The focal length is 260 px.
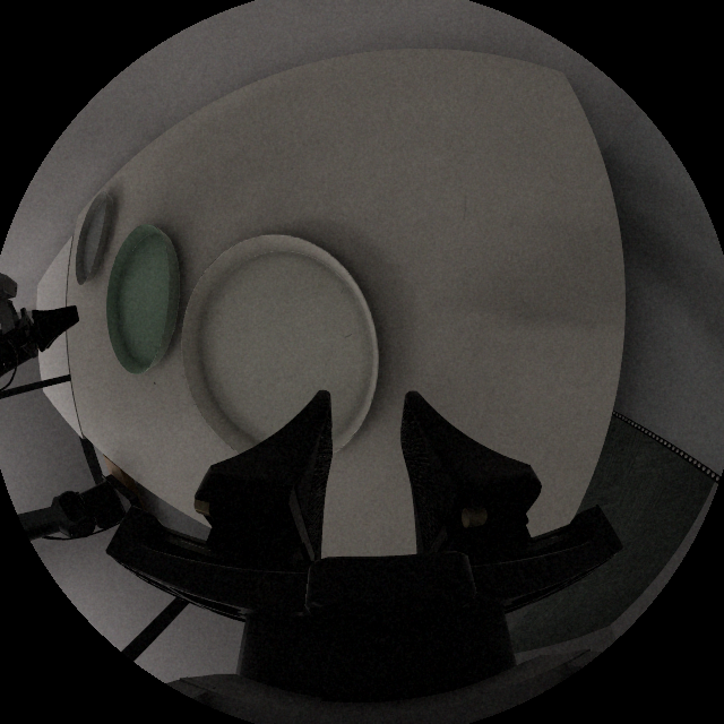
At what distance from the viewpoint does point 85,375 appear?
330 millimetres

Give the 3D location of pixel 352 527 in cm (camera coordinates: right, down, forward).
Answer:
(-0.9, 15.9, 21.5)

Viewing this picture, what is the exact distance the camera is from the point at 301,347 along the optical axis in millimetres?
195

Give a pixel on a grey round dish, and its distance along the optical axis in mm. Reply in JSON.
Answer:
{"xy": [91, 251], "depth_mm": 276}

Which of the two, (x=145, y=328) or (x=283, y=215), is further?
(x=145, y=328)

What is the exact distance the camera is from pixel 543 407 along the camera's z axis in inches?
6.36

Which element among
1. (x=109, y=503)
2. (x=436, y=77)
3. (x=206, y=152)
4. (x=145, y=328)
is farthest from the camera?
(x=109, y=503)

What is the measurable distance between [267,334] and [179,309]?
0.124 metres

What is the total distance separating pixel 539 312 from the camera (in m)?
0.153

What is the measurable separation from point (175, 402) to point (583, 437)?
0.410 metres

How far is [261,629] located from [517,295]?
20.3 cm

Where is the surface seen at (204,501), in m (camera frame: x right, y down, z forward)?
(-0.035, 0.031, 0.044)

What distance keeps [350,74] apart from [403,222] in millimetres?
198

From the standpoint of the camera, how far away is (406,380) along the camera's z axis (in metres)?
0.183

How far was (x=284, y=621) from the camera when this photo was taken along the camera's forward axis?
0.95 inches

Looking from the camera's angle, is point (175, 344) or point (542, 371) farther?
point (175, 344)

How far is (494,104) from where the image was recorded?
0.126 metres

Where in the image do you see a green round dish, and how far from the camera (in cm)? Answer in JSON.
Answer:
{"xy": [128, 307], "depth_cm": 24.8}

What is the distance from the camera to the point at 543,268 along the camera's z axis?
14.7cm
